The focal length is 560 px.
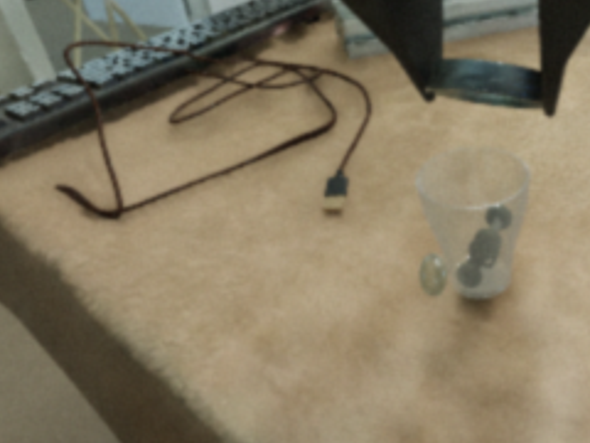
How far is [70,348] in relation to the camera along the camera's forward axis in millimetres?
420

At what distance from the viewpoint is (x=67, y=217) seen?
0.40m

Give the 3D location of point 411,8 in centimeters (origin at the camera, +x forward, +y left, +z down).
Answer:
(16.9, -3.7, -6.8)

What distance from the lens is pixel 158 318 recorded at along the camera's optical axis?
0.31 meters

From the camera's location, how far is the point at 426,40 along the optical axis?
180mm

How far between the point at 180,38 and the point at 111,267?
335 mm

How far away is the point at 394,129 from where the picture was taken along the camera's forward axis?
0.41m

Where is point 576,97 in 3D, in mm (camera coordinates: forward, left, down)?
(390, -217, -94)

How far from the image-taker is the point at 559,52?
14.0 cm

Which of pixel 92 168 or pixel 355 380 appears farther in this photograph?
pixel 92 168

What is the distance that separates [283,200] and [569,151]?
0.19 m

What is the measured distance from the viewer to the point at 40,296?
42.3 cm

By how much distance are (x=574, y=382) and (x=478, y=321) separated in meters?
0.05

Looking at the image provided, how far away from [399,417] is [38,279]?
271 millimetres

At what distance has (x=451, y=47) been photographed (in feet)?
1.69

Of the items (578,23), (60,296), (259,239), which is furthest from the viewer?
(60,296)

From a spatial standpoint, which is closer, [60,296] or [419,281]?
[419,281]
